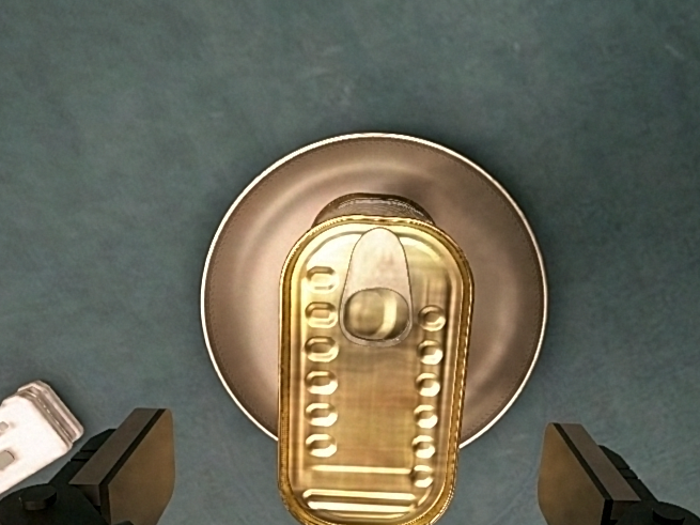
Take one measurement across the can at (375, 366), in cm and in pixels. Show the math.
True size ≈ 5.4 cm
Edges: (277, 365), (467, 368)
Apparent size = √((467 − 277)² + (368 − 365)²) = 190 px
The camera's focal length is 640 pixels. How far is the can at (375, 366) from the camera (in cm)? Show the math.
Distance from the camera = focal length × true size ÷ apparent size = 640 × 5.4 ÷ 190 = 18.2 cm
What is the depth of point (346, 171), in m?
0.252
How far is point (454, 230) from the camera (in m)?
0.262
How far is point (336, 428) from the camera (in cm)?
19.1
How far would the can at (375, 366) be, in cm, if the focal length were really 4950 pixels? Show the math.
Distance from the camera = focal length × true size ÷ apparent size = 4950 × 5.4 ÷ 190 = 140.7 cm
